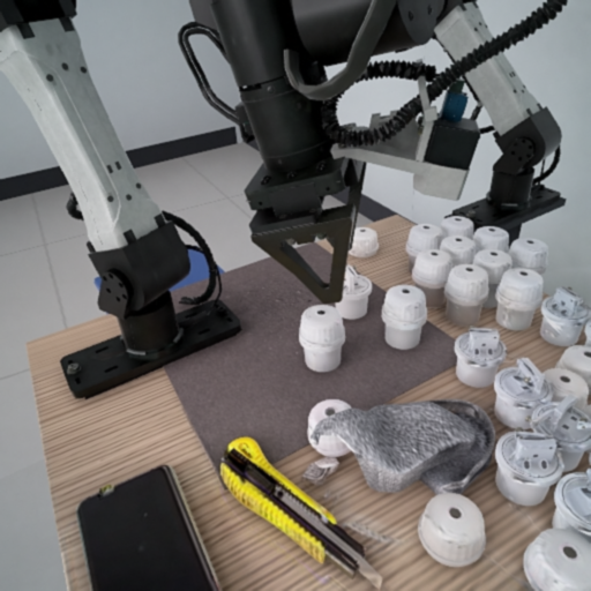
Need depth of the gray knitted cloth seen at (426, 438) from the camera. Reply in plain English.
41.9 centimetres.
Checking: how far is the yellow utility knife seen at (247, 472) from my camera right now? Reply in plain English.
Estimated at 41.9 centimetres.
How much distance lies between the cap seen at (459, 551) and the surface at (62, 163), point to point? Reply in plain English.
That's roughly 46.2 centimetres.
